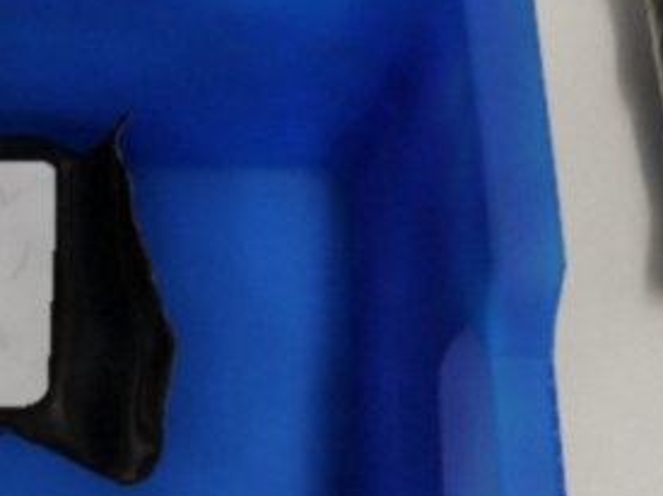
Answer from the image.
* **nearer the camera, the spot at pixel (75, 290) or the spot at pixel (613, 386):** the spot at pixel (75, 290)
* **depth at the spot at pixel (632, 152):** 22 cm
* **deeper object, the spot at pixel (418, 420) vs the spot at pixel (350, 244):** the spot at pixel (350, 244)
